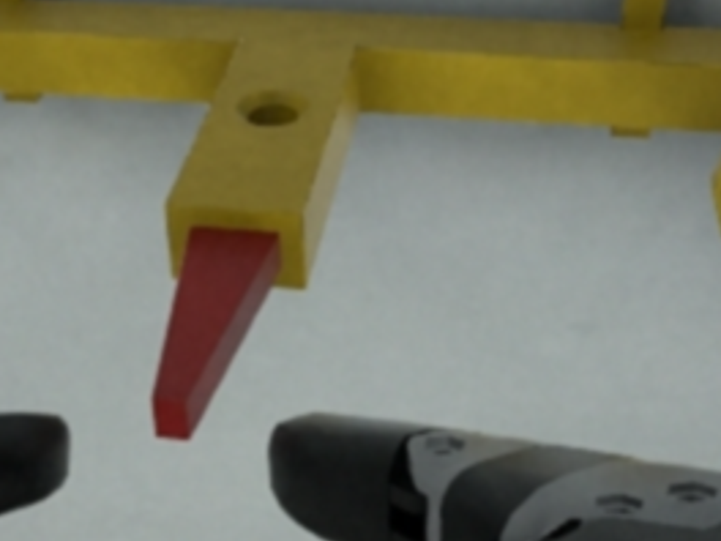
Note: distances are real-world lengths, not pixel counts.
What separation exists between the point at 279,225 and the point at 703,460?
12.5 cm

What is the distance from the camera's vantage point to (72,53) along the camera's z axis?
0.236 m

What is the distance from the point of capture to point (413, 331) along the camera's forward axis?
0.279 meters

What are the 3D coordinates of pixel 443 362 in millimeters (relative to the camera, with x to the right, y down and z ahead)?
(15, 17, 282)

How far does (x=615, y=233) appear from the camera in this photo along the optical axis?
0.260 meters

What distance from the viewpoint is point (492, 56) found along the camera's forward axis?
0.226m

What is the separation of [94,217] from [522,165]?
78mm

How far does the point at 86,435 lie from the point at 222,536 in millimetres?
36

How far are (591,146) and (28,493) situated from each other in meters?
0.124

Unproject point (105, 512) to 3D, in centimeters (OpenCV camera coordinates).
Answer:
(-5.4, 5.1, 31.9)

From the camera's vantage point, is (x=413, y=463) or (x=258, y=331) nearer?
(x=413, y=463)

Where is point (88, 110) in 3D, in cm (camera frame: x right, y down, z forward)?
(-4.7, -2.8, 26.2)

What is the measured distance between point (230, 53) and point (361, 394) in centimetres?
8.3

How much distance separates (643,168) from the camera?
0.252 m

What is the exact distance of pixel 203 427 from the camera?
0.986 ft

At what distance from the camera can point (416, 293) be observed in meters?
0.274

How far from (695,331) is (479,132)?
5.3cm

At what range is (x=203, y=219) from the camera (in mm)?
194

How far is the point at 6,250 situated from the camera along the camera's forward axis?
0.925 feet
